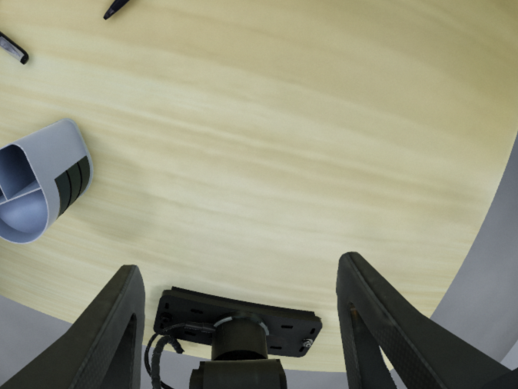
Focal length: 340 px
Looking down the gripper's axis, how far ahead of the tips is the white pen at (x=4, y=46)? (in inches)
9.5

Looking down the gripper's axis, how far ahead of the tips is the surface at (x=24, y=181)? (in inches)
6.0

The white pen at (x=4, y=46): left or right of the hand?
left

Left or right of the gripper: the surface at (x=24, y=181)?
left

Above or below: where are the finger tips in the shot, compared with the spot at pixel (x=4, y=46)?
below

